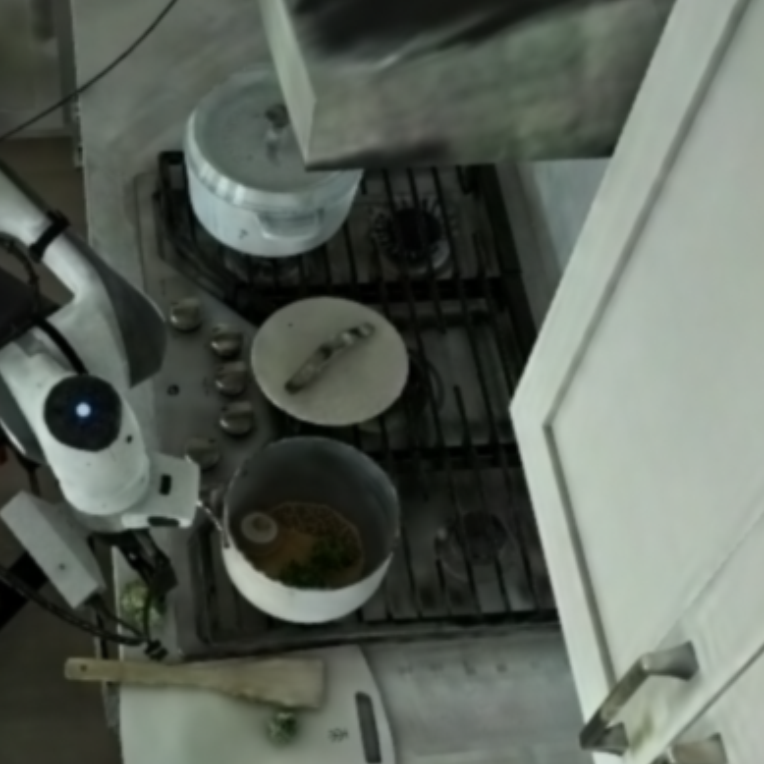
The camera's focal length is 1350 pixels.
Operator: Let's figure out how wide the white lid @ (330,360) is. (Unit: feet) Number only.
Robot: 0.7
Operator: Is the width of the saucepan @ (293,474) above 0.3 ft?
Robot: yes
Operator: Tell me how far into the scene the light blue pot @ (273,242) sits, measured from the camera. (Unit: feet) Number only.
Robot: 5.8
